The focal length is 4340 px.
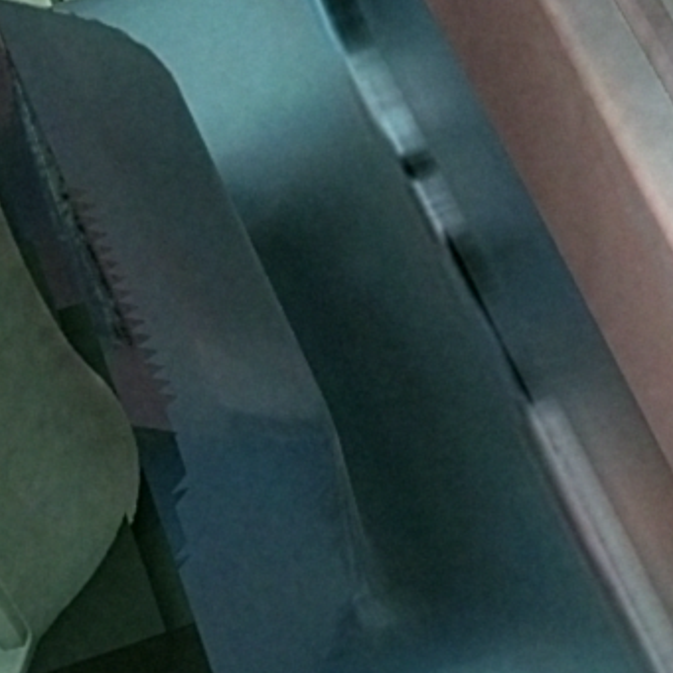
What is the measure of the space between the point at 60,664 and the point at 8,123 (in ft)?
0.819

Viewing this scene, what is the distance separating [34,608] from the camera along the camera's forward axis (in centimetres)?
133.6

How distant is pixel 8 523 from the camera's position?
1313 mm

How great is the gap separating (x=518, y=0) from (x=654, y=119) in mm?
111

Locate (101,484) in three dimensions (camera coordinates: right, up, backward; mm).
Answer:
(-73, -46, -1357)

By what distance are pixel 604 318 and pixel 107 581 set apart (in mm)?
344

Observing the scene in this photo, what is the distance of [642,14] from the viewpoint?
149.2 centimetres

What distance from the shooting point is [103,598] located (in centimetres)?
134.8

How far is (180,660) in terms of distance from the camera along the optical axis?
1.376 meters

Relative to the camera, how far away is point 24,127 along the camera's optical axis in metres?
1.526

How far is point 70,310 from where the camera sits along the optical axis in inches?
57.07

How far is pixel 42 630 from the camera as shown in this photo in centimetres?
134.3

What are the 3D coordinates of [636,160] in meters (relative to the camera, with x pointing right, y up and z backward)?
(0.101, 0.059, -1.462)

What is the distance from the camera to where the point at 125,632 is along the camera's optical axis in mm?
1339

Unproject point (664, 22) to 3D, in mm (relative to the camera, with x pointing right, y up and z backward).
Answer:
(112, 108, -1488)
